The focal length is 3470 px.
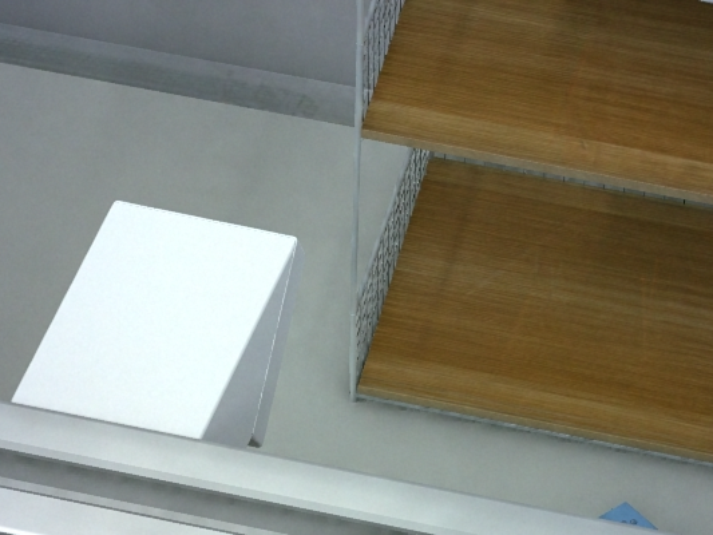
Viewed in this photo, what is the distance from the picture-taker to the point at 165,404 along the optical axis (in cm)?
87.4

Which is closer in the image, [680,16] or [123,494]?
[123,494]

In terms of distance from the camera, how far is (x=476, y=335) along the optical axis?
213.1cm

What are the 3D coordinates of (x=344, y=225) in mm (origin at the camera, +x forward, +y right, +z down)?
(2209, -8, -27)

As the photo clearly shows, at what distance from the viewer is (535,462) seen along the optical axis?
2.090 m

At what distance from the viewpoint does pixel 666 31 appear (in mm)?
1974

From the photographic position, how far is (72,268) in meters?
2.187

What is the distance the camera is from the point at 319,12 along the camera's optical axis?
2.256m

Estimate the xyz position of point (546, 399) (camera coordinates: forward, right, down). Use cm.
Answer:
(209.9, 11.5, 8.0)

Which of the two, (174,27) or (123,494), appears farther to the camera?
(174,27)

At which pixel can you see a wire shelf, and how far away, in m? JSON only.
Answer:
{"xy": [555, 79], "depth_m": 1.951}

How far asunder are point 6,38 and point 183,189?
191mm

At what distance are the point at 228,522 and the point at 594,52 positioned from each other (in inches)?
44.40

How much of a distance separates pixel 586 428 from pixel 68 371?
122.5cm

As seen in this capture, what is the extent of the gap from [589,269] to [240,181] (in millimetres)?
237

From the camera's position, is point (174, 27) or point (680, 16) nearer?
point (680, 16)

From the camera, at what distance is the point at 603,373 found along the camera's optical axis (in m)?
2.112

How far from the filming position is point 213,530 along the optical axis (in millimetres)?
848
